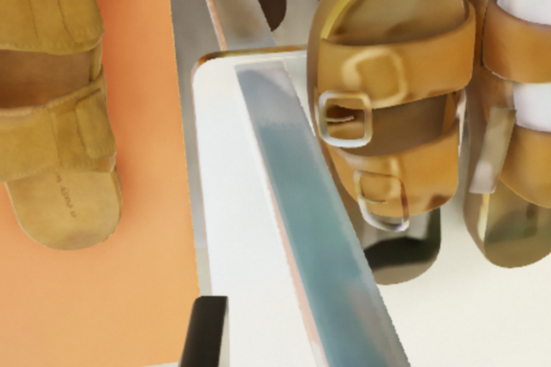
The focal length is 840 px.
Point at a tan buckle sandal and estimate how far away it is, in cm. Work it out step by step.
Location: (390, 117)
Opposite edges: (309, 110), (462, 125)
Apparent size = √((462 - 309)² + (125 - 110)²) = 154 px
True size ≈ 9.9 cm
Distance = focal length · true size / apparent size = 840 · 9.9 / 154 = 54.0 cm
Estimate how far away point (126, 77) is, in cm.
54.1
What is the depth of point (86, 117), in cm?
48.0
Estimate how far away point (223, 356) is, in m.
0.137
